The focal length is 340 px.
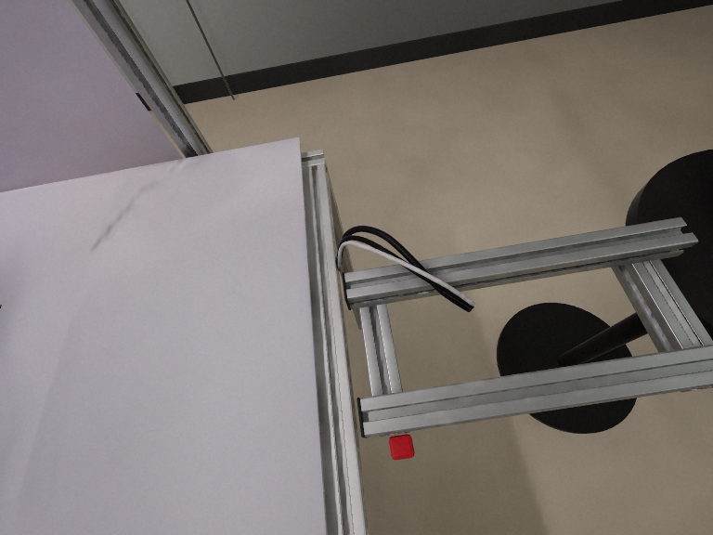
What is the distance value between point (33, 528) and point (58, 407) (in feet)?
0.328

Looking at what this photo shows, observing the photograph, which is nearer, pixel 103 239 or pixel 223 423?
pixel 223 423

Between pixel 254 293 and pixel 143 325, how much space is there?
0.127 meters

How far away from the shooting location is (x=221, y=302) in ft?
1.229

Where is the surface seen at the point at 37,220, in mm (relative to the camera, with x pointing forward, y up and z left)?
(468, 65, 441)

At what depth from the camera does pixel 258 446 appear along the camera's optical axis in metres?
0.302

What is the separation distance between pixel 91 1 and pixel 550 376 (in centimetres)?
55.8

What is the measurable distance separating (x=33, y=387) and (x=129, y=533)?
7.48 inches

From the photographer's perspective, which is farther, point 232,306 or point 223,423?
point 232,306

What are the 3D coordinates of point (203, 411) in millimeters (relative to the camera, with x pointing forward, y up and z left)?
(322, -137, 145)

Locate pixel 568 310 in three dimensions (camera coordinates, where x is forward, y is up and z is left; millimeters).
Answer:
(1071, -137, -672)

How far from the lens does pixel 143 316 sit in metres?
0.378

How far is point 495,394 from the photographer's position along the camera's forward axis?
0.286 metres

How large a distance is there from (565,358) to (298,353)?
911mm

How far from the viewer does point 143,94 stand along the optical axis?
0.416m

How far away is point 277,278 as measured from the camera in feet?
1.249

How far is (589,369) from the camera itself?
0.279 meters

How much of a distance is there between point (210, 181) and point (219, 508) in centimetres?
37.7

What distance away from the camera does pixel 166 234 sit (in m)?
0.429

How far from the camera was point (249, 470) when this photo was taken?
29.4 cm
